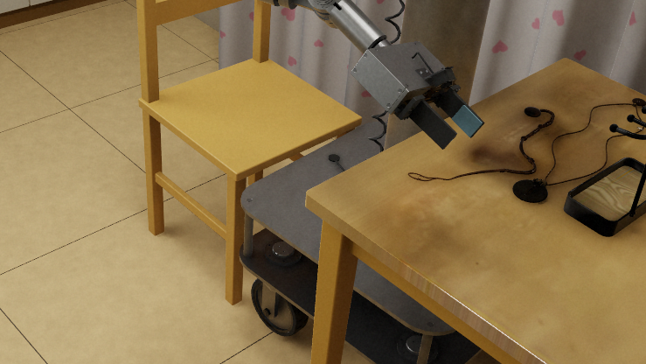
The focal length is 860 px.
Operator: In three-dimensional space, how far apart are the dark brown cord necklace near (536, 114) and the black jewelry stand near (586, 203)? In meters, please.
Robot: 0.29
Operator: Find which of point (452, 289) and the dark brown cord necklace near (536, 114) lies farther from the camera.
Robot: dark brown cord necklace near (536, 114)
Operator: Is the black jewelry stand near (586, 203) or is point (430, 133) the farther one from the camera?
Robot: black jewelry stand near (586, 203)
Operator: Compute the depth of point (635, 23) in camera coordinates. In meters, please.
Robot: 1.84
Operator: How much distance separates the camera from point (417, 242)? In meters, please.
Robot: 1.34
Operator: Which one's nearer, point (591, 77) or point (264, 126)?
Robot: point (591, 77)
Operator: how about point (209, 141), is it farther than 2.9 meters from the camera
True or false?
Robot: False.
